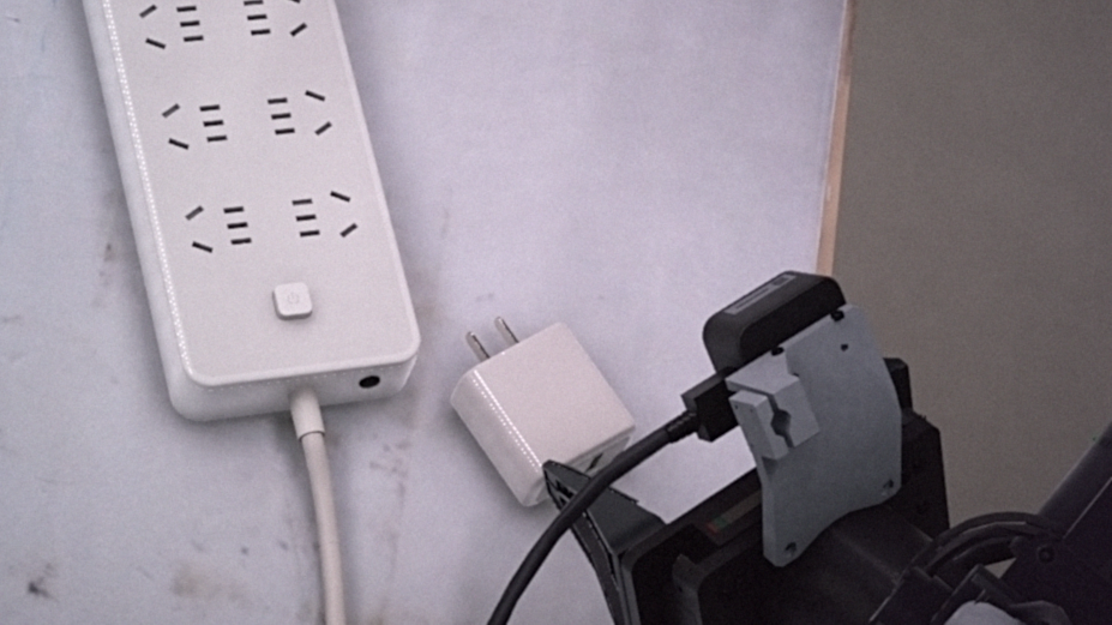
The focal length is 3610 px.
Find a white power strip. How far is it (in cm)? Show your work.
Pixel: (253, 325)
Edge pixels: (121, 174), (364, 120)
Span in pixels = √((364 - 121)² + (174 - 120)²) = 249 px
Actual span ≈ 9.0 cm
Depth = focal length · actual span / span in pixels = 3610 · 9.0 / 249 = 130.5 cm
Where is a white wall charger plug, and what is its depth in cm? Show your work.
Pixel: (564, 418)
Edge pixels: (477, 440), (591, 361)
Span in pixels = √((591 - 477)² + (440 - 361)²) = 139 px
Actual span ≈ 4.9 cm
Depth = focal length · actual span / span in pixels = 3610 · 4.9 / 139 = 127.3 cm
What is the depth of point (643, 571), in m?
1.146
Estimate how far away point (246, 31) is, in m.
1.316
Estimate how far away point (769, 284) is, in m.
1.139
